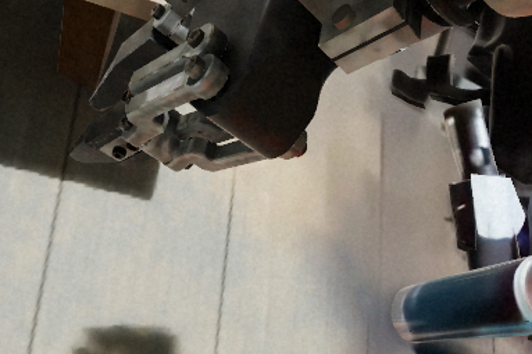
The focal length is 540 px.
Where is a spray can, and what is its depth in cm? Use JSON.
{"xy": [499, 300], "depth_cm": 48.0}
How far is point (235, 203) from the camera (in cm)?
59.5
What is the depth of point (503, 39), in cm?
67.0
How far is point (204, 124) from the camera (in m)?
0.175
